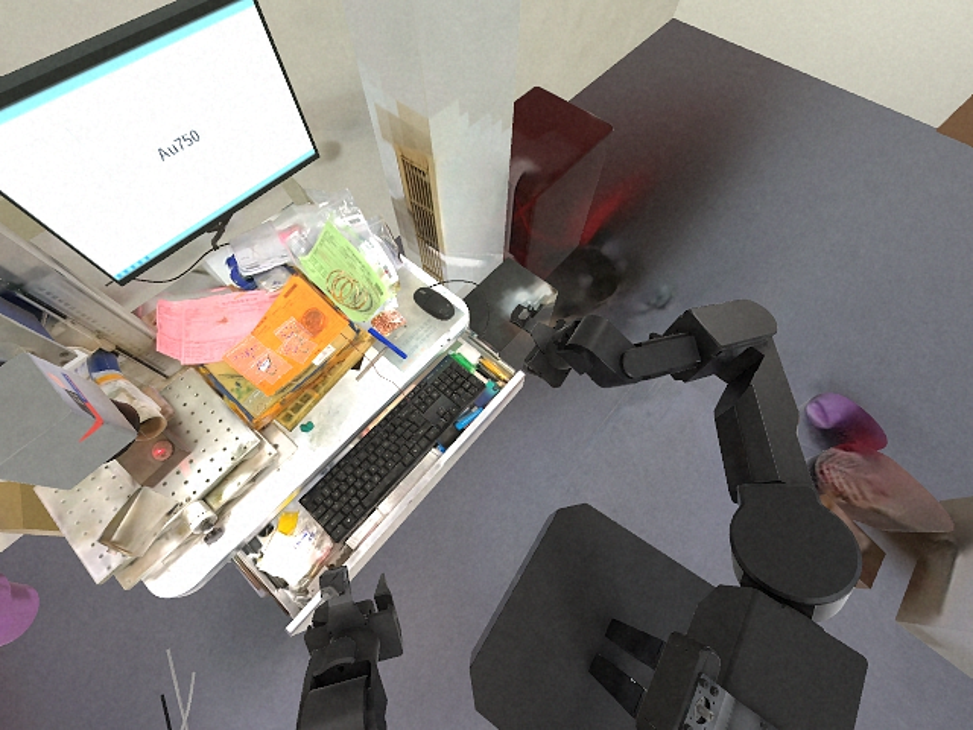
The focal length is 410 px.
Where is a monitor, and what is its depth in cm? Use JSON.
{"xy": [193, 151], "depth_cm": 67.8}
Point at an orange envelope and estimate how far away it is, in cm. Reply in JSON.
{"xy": [321, 318], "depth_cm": 87.2}
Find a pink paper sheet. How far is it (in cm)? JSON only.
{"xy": [234, 320], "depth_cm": 86.8}
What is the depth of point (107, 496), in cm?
68.9
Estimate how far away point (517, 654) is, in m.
1.10
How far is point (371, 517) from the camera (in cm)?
82.9
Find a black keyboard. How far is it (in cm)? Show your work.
Location: (344, 479)
Edge pixels: (317, 523), (469, 371)
Size in pixels = √((469 - 317)² + (523 - 371)²) = 215 px
Actual size ≈ 43.4 cm
Distance from the camera = focal length · actual size / size in pixels = 410 · 43.4 / 215 = 82.8 cm
